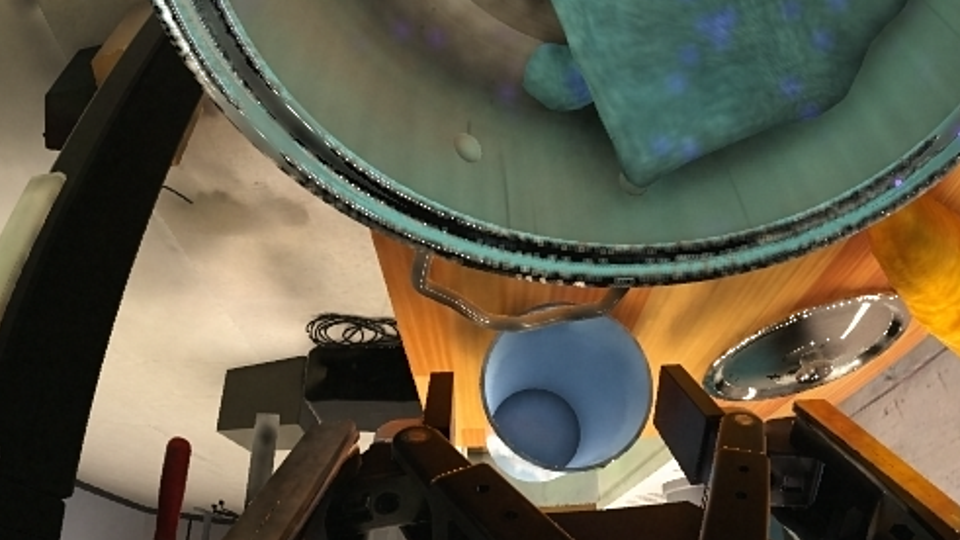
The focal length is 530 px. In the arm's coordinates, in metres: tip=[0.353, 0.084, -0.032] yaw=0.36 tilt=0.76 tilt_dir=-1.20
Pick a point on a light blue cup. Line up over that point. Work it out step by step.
Light blue cup: at (599, 378)
Where the gripper would land: (552, 349)
Error right in the picture: about 0.016 m
Error up in the picture: about -0.004 m
Picture right, in the arm's axes = (cos(yaw), sin(yaw)) = (cos(0.36), sin(0.36)) = (0.936, 0.352)
Picture up, in the arm's axes = (-sin(yaw), cos(yaw)) = (-0.352, 0.936)
Move = error right * picture right + error up * picture up = 0.016 * (0.936, 0.352) + (-0.004) * (-0.352, 0.936) = (0.016, 0.002) m
New position = tip + move = (0.353, 0.084) + (0.016, 0.002) = (0.369, 0.086) m
Length of the move = sqrt(0.016^2 + 0.002^2) = 0.016 m
Lined up before moving (within 0.02 m)? 0.016 < 0.02, so yes
